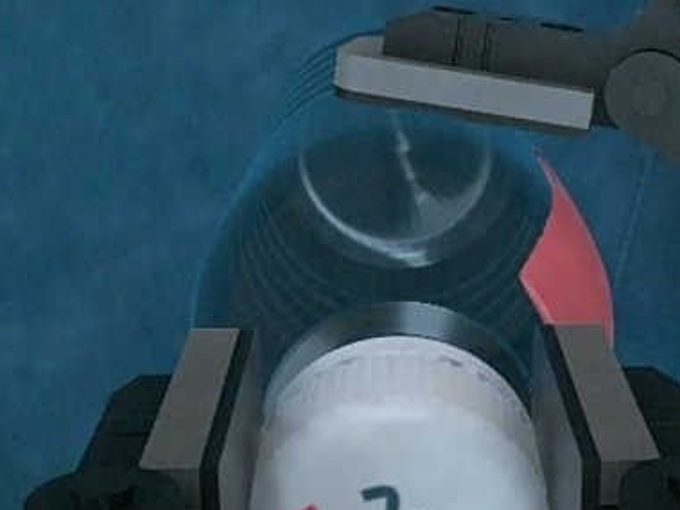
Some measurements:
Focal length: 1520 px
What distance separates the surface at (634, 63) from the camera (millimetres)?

206

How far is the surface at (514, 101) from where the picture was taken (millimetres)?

212

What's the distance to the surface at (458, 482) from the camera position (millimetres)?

147

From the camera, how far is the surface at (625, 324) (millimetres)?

338

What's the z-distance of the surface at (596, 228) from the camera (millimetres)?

332

